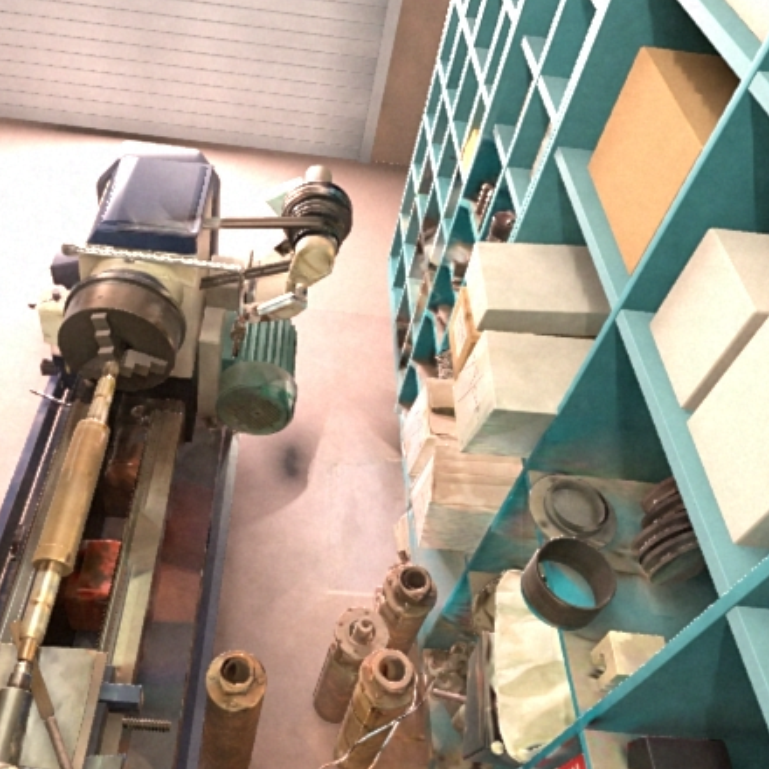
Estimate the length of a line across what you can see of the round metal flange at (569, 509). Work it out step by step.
Physical size ≈ 15.6 cm
Opposite edges: (527, 500), (616, 519)
Size in pixels = √((616 - 527)² + (519 - 500)²) = 91 px
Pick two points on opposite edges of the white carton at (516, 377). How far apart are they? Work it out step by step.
Physical size ≈ 24.4 cm
Opposite edges: (477, 454), (538, 335)
Size in pixels = √((538 - 477)² + (454 - 335)²) = 134 px
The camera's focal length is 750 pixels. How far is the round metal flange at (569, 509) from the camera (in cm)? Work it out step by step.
Depth = focal length × physical size / size in pixels = 750 × 15.6 / 91 = 128.6 cm
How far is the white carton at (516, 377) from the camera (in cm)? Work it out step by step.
Depth = focal length × physical size / size in pixels = 750 × 24.4 / 134 = 136.6 cm
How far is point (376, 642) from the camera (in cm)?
184.6
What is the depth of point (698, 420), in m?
0.914
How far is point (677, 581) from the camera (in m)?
1.243
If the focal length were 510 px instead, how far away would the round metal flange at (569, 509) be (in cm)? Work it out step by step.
Depth = focal length × physical size / size in pixels = 510 × 15.6 / 91 = 87.4 cm
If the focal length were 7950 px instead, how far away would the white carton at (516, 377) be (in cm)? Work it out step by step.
Depth = focal length × physical size / size in pixels = 7950 × 24.4 / 134 = 1447.6 cm
